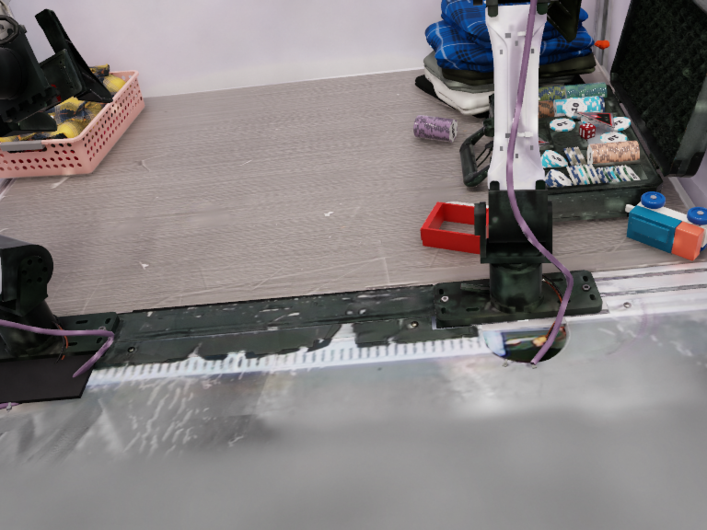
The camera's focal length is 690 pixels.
- farthest of the toy located at [672, 225] and the grey folded cloth located at [433, 62]: The grey folded cloth.
- distance camera to the surface at [700, 523]: 0.59 m.
- the pink laundry basket located at [71, 167]/the surface at [270, 381] farther from lens: The pink laundry basket located at [71, 167].
